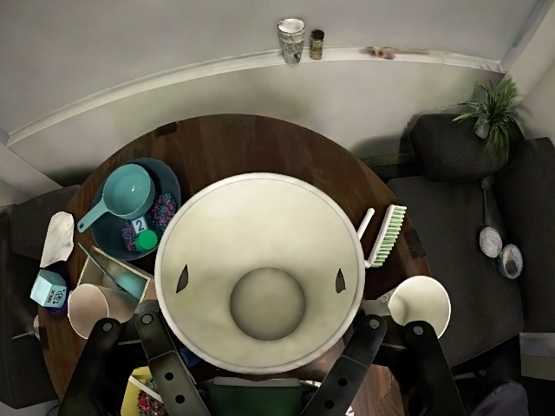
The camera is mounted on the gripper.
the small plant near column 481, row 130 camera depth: 97cm.
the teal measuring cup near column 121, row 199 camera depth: 43cm.
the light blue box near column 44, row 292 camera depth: 34cm.
